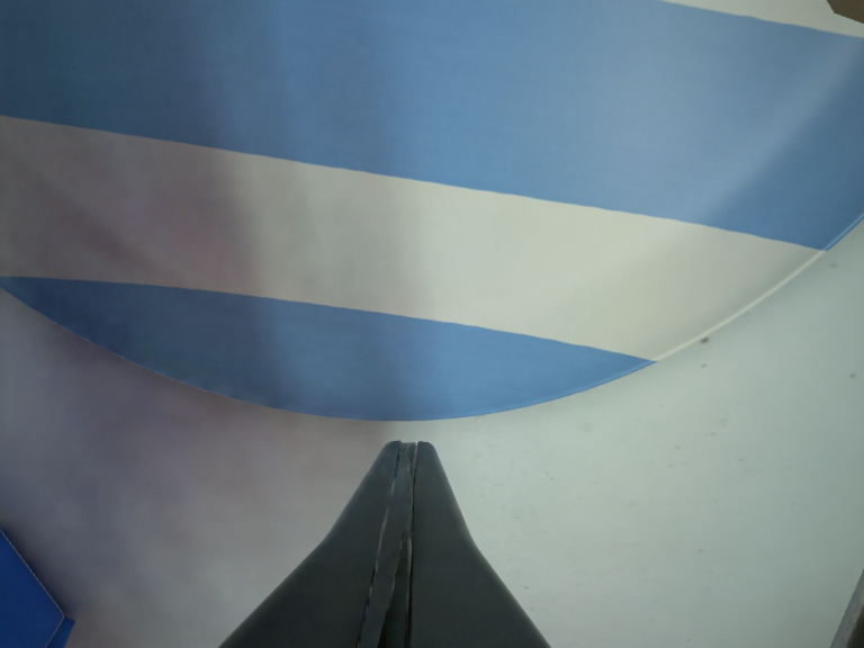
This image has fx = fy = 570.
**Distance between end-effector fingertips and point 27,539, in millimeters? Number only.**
129

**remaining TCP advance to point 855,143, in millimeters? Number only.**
25

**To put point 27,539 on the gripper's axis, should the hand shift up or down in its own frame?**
down

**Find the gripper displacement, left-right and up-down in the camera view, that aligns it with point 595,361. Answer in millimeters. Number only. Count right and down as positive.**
39, -8

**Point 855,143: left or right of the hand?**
right

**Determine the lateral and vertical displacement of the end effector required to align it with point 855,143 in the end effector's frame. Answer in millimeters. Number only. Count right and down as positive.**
78, -52

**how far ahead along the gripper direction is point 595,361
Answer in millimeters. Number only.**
23

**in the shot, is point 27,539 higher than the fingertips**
no

